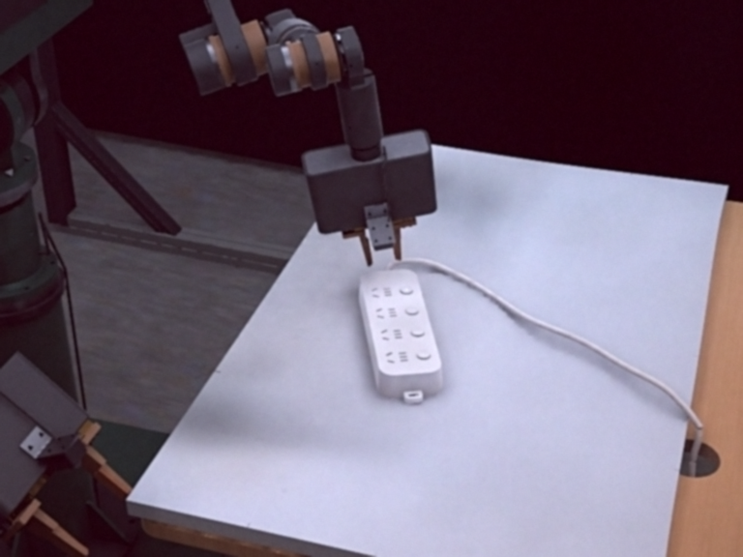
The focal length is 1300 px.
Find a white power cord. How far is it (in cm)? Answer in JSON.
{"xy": [635, 372], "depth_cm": 139.4}
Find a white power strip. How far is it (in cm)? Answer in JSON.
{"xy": [404, 365], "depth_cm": 138.5}
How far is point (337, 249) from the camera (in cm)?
164.0
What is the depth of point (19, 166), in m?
1.530
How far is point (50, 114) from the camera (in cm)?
285.6
